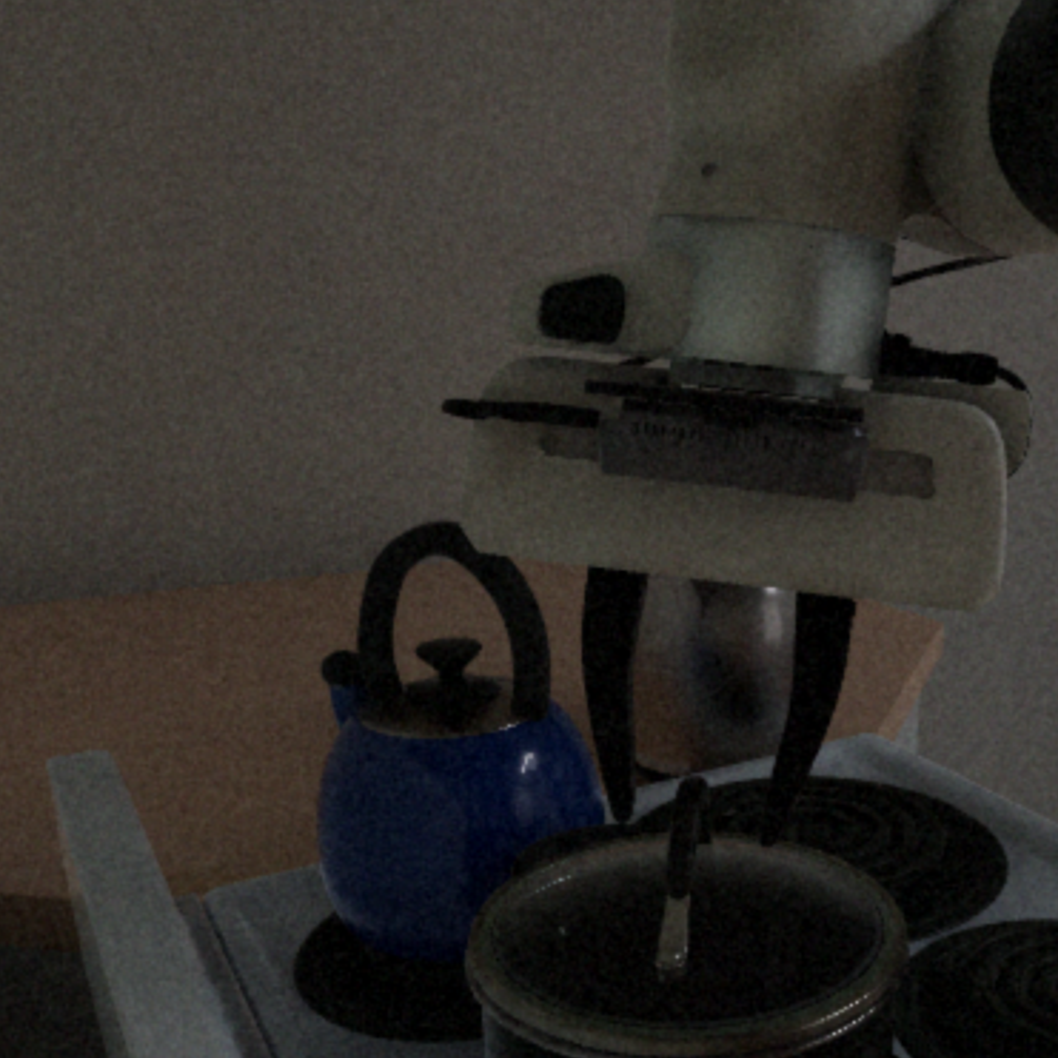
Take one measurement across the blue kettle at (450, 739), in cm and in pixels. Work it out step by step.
Actual span: about 13.2 cm
Endpoints: (319, 786), (558, 702)
Span in pixels = sqrt((558 - 319)^2 + (786 - 702)^2) = 253 px
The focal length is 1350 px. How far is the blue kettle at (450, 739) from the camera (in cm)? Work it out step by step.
Distance from the camera = focal length * actual span / span in pixels = 1350 * 13.2 / 253 = 70.4 cm
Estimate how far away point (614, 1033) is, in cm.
47.2
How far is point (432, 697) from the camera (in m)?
0.710
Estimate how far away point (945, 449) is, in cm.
47.6
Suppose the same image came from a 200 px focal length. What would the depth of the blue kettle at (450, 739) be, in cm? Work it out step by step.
Distance from the camera = focal length * actual span / span in pixels = 200 * 13.2 / 253 = 10.4 cm
